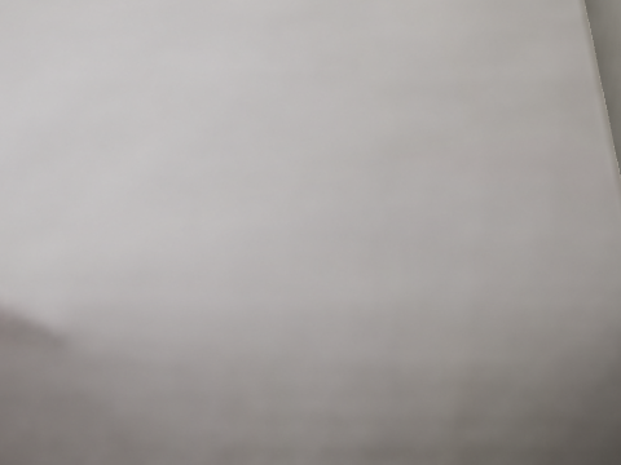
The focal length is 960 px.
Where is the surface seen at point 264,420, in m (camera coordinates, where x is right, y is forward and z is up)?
(-0.004, 0.075, -0.015)

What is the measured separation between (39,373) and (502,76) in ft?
0.15

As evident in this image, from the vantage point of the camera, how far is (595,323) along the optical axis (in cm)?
7.8

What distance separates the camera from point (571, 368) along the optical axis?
0.08m

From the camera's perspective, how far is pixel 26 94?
3.07 inches

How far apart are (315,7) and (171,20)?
1.2cm

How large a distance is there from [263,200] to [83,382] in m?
0.02

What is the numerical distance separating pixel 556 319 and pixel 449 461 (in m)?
0.01

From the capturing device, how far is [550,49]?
0.08 metres

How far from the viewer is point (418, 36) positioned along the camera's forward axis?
8.1 cm

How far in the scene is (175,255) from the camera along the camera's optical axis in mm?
77

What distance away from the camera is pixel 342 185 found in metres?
0.08

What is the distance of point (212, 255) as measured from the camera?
77mm

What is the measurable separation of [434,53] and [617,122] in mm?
45

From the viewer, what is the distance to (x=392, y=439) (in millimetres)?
75

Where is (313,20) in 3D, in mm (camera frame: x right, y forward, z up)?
(0, 80, 18)

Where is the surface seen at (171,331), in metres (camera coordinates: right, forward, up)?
(-0.011, 0.076, -0.008)
